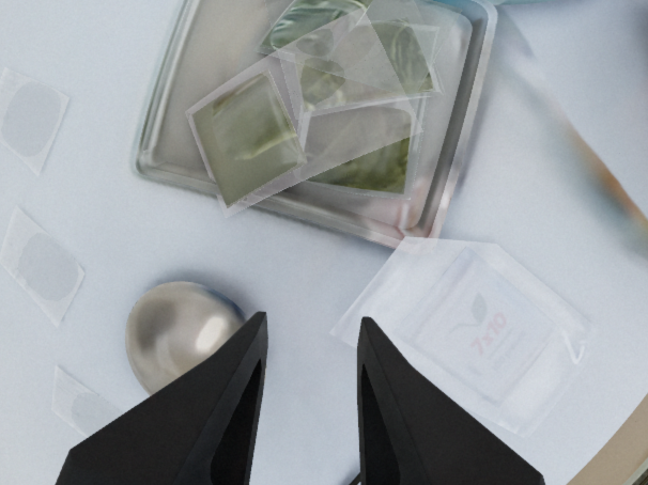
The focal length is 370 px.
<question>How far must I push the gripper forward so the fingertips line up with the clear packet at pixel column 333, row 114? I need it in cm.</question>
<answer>7.8 cm.</answer>
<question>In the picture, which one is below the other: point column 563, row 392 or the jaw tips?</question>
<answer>In the picture, point column 563, row 392 is below the jaw tips.</answer>
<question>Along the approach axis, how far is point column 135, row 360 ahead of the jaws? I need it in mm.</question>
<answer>51 mm or so.</answer>
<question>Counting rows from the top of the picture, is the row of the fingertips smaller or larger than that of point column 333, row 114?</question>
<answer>The row number is larger for the fingertips.</answer>
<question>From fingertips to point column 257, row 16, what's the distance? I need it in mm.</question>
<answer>Around 169 mm, I'd say.</answer>
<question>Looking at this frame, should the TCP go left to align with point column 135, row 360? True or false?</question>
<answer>True</answer>
